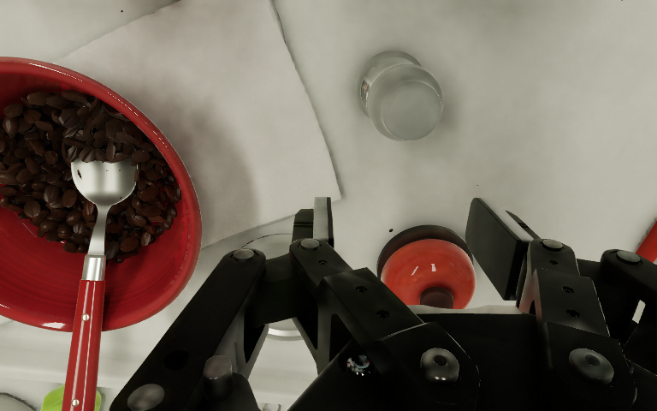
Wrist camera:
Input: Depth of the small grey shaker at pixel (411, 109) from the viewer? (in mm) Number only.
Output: 194
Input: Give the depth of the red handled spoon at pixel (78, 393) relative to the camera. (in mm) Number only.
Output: 246
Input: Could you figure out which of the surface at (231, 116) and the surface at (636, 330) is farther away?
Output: surface at (231, 116)
